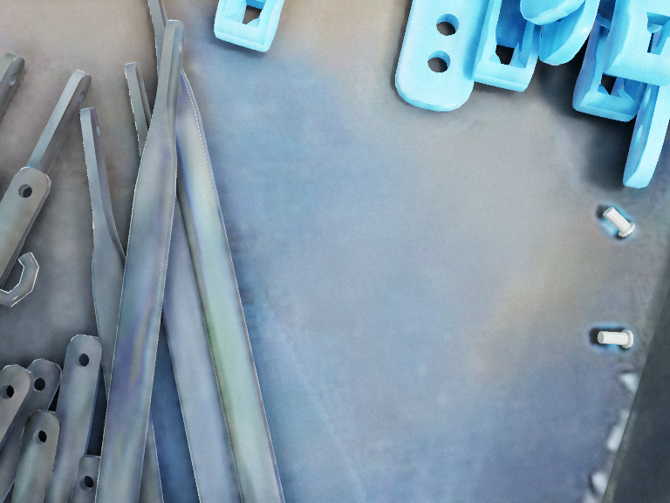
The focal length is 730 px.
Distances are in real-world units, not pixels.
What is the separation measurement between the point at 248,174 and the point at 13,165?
0.038 m

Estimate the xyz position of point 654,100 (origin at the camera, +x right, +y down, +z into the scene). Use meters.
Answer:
(0.044, -0.021, 0.104)

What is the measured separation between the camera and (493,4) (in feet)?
0.363

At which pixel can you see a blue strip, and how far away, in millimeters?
(425,45), 114 millimeters

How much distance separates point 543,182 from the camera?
4.53 inches

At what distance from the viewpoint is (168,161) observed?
0.106 meters

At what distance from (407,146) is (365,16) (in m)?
0.023

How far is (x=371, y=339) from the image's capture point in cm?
11.2

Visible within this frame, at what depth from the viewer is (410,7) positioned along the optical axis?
118 mm

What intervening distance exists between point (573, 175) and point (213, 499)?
73mm

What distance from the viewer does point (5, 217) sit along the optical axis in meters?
0.104

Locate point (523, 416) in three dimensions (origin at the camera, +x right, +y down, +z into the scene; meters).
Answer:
(0.028, 0.025, 0.111)

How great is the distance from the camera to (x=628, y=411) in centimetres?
11.1

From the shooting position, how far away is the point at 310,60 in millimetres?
117

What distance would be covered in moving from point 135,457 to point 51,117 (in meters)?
0.052
